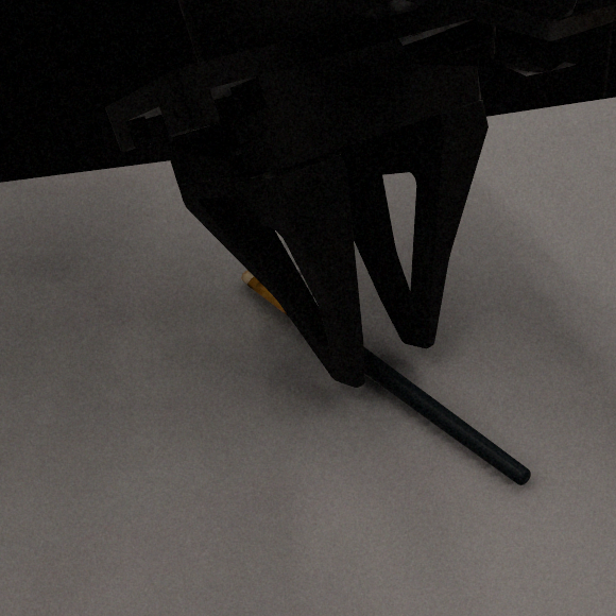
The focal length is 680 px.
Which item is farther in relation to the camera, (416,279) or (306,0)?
(416,279)

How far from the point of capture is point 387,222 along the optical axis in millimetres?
234

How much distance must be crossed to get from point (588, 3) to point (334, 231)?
8.0 cm

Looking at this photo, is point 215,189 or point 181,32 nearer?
point 215,189

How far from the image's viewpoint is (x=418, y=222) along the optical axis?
0.674 feet

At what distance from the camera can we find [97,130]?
1.351m

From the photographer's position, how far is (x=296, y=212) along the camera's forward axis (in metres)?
0.166

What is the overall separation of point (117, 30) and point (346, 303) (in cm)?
127.6

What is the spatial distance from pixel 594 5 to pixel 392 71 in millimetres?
67

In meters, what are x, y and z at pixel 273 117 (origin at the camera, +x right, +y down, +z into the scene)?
(-0.008, -0.045, 0.158)

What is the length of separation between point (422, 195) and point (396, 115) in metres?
0.031

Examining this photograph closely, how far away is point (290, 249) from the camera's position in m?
0.181

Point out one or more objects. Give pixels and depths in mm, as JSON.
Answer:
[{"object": "makeup brush", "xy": [492, 449], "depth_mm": 193}]

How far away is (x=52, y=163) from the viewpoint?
1399 mm

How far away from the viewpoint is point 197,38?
0.183m

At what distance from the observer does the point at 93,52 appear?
4.220ft

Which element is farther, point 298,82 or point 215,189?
point 215,189

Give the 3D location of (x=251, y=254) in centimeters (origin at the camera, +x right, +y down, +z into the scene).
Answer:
(-1.8, -1.7, 21.2)
